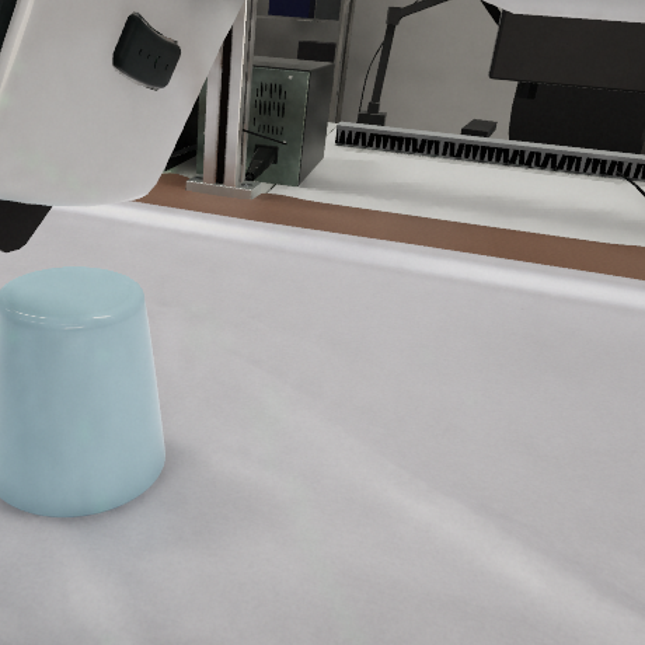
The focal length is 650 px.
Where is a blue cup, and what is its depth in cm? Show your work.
Pixel: (41, 449)
Edges: (76, 266), (76, 517)
Apparent size = 517 - 266 = 251 px
Actual size: about 10.3 cm
Distance from the camera = focal length * actual size / apparent size = 650 * 10.3 / 251 = 26.7 cm
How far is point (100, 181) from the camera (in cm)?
12.5
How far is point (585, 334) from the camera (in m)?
0.457
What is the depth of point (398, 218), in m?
0.713
